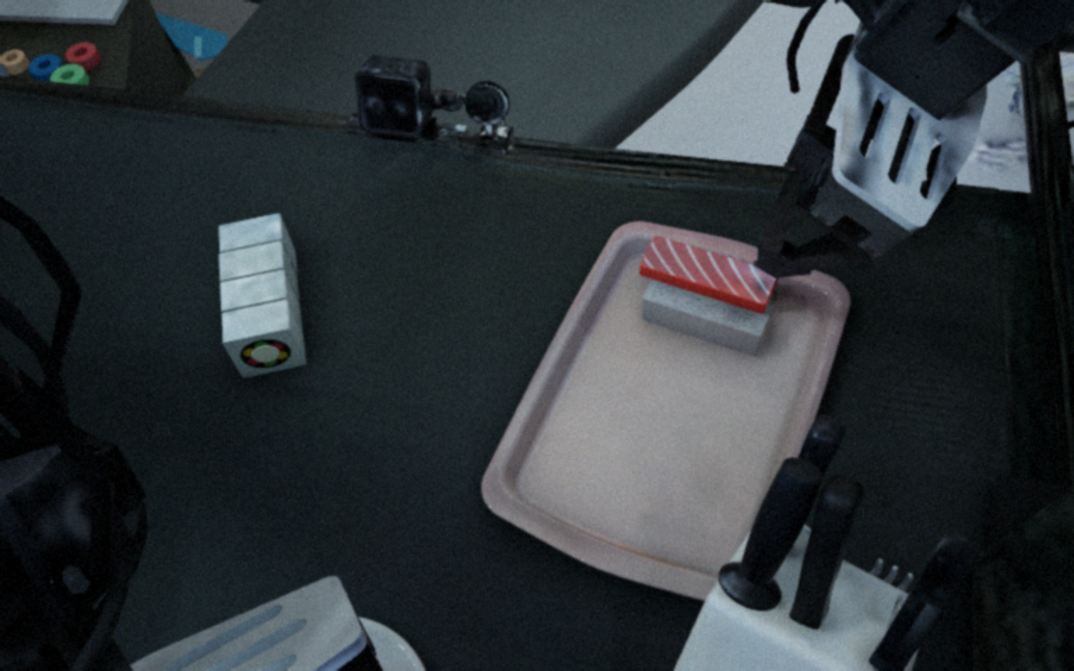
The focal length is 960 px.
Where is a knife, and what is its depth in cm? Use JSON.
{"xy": [950, 551], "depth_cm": 30.5}
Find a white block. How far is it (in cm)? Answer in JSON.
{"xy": [237, 241], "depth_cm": 58.4}
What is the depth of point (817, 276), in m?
0.572
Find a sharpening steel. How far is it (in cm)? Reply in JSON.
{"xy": [779, 536], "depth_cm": 32.9}
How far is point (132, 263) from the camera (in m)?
0.629
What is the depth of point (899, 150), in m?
0.414
